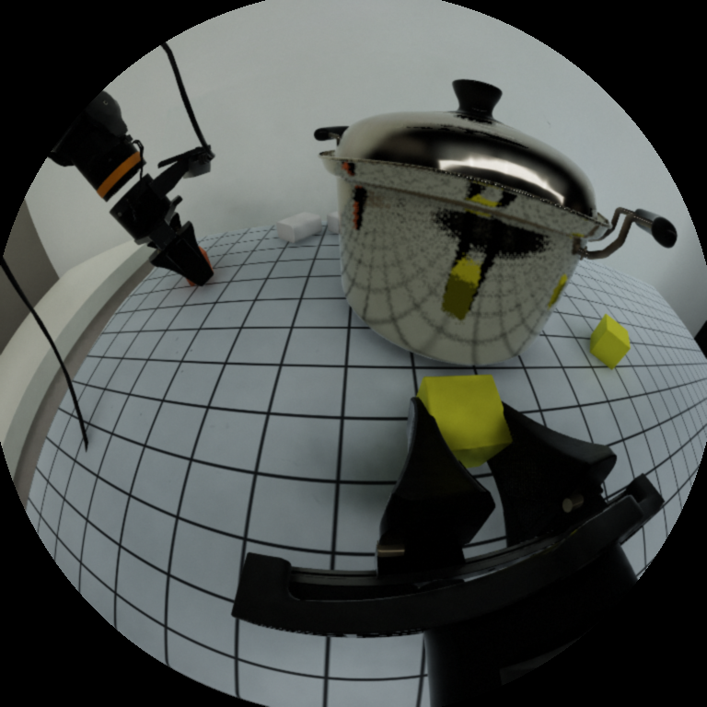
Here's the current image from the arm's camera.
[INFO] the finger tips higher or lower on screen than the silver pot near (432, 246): lower
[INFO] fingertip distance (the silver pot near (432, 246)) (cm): 8.0
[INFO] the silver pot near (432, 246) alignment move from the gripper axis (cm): left 1.0, up 7.5
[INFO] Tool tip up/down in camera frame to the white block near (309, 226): up
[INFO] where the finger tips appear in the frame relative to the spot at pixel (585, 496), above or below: above
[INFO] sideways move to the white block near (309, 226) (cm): left 10.9
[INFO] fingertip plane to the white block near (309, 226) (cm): 25.3
